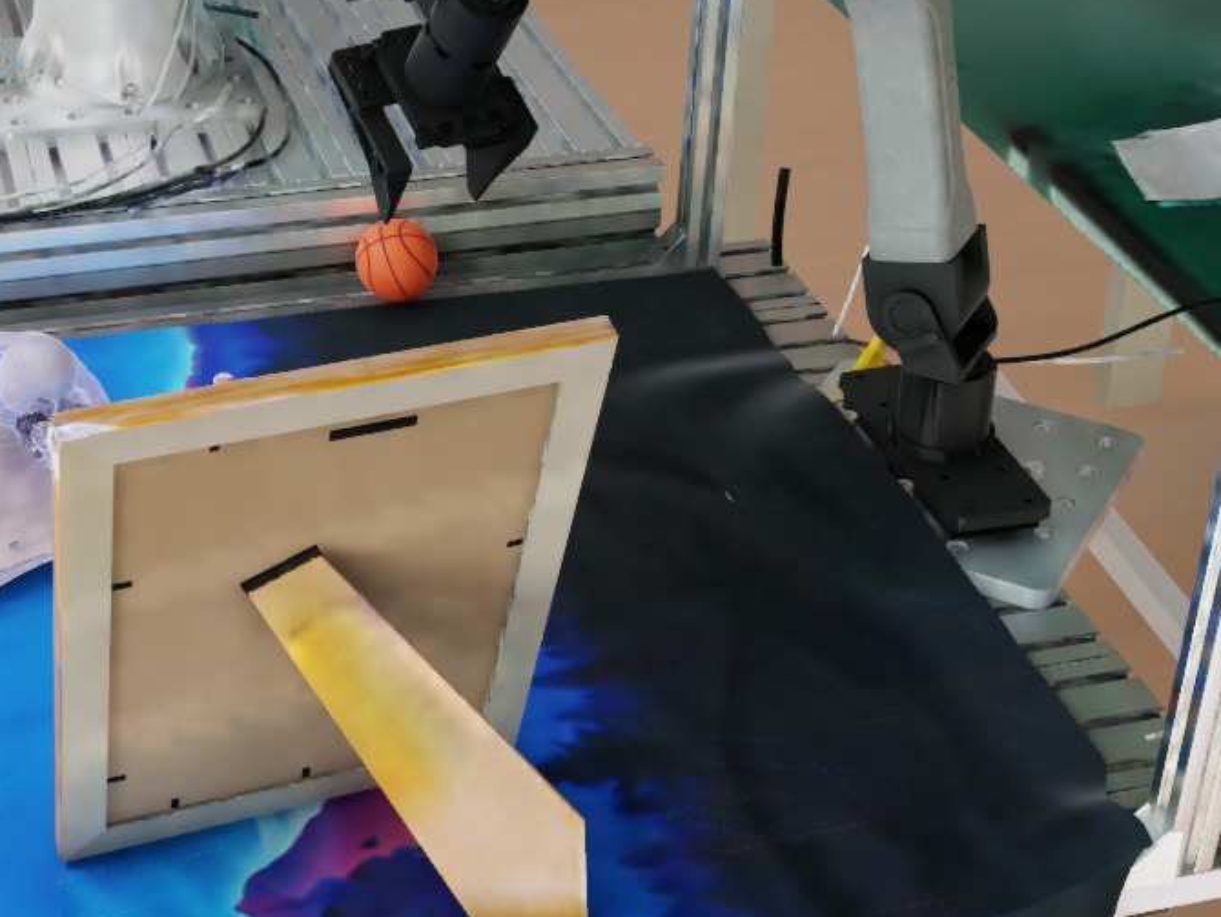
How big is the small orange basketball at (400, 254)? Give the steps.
True span ≈ 6.1 cm
Endpoints: (368, 288), (424, 231)
Span in the image = sqrt((424 - 368)^2 + (288 - 231)^2) = 80 px
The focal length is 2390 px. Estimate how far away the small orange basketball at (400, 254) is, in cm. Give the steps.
Depth = focal length * true span / span in the image = 2390 * 6.1 / 80 = 182.2 cm
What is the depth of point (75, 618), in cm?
111.2
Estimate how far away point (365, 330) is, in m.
1.80
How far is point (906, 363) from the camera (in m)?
1.55
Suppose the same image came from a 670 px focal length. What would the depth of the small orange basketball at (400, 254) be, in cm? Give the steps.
Depth = focal length * true span / span in the image = 670 * 6.1 / 80 = 51.1 cm
